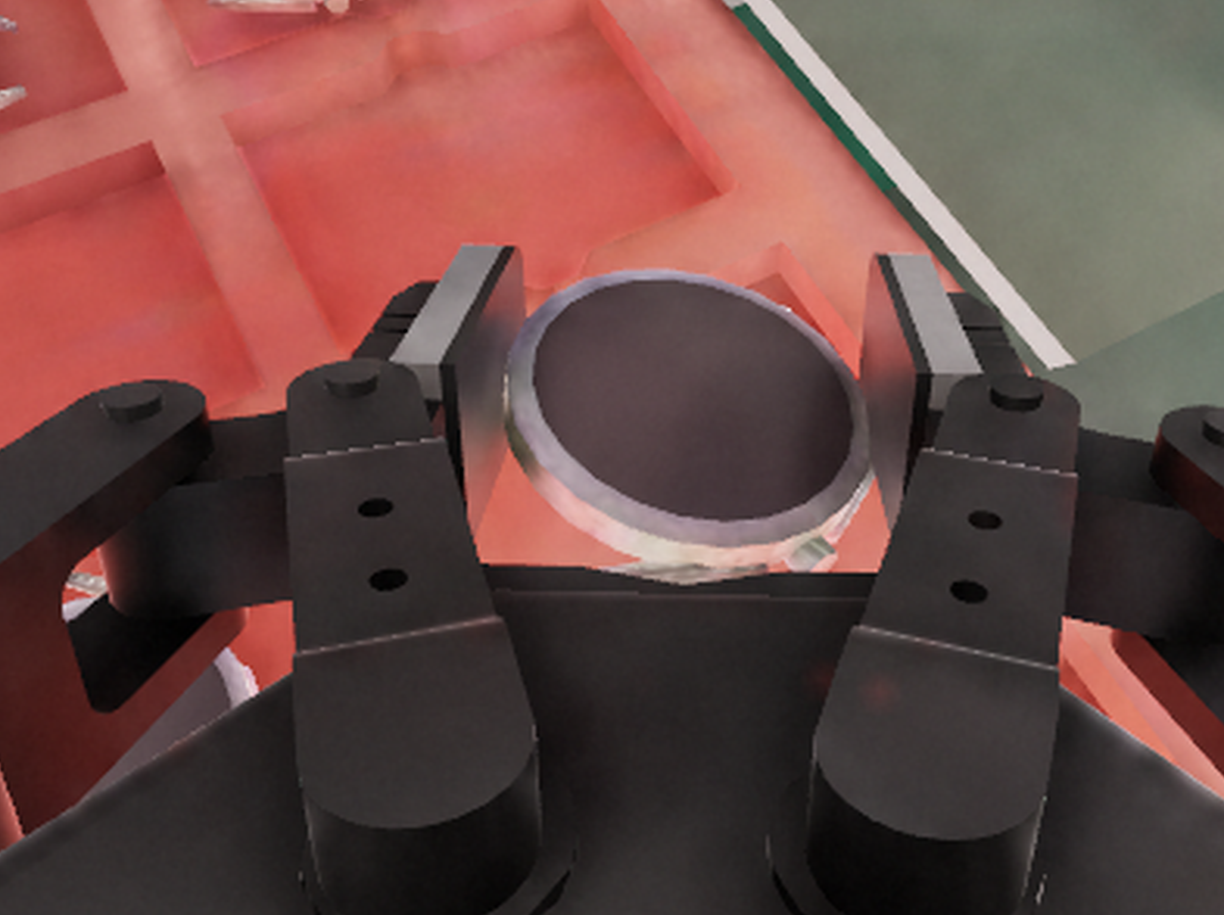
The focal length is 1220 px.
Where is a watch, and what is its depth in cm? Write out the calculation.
Position in the image: (721, 371)
Opposite edges: (508, 440), (865, 408)
Apparent size = √((865 - 508)² + (440 - 408)²) = 358 px
Physical size ≈ 4.5 cm
Distance from the camera = focal length · physical size / apparent size = 1220 · 4.5 / 358 = 15.3 cm
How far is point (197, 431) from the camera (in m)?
0.11
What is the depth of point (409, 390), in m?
0.11
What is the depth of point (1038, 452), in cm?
10.6
